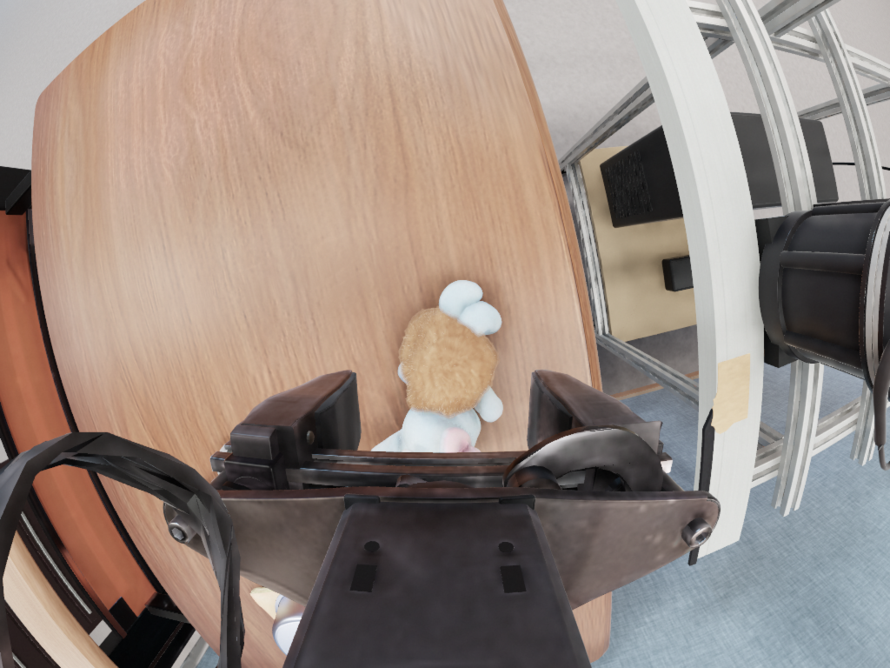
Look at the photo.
Per the wrist feed, pointing the jaws at the point at (162,185) needs a move up.
To point right at the point at (378,418), I need to shift 3.4 cm to the left and 3.4 cm down.
Compared with the fingertips, the point at (162,185) sits off to the side by 16.9 cm to the left.
For a straight-on approach to the point at (193,102), shift the end effector 15.1 cm to the left and 15.2 cm up.
